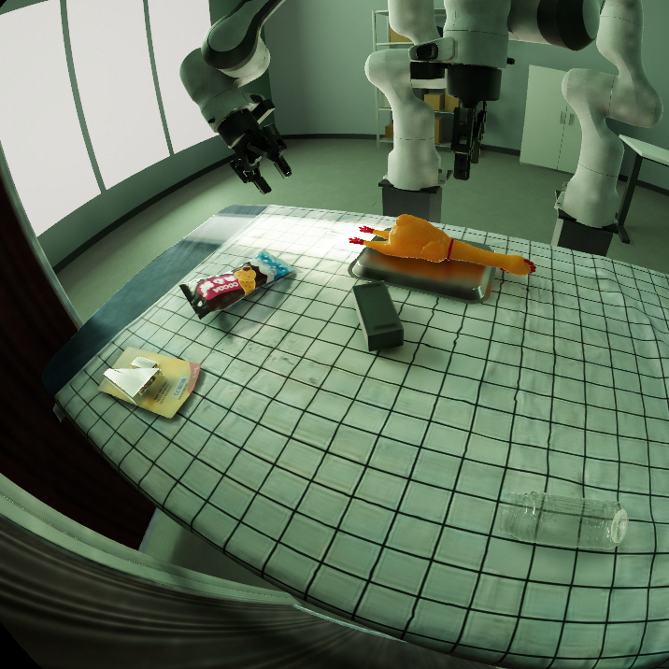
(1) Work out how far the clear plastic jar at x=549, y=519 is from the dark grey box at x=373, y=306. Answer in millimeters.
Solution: About 345 mm
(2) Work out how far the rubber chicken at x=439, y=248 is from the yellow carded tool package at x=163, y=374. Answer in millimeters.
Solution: About 479 mm
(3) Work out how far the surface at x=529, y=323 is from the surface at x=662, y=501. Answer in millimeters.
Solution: About 322 mm
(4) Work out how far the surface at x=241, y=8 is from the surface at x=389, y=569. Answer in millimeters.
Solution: About 789 mm
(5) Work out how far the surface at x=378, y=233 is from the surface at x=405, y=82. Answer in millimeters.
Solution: About 436 mm
